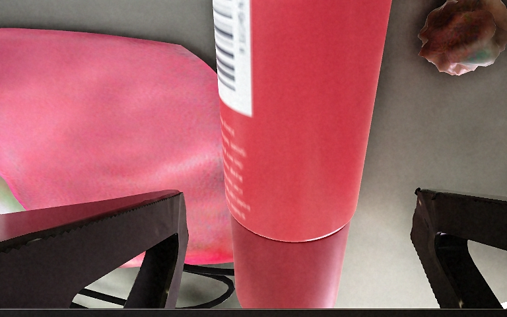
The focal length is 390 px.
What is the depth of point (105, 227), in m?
0.05
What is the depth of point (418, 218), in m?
0.10
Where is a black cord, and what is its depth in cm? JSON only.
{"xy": [220, 273], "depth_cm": 13.5}
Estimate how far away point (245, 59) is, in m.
0.07
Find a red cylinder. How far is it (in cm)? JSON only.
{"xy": [269, 113], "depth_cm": 7.4}
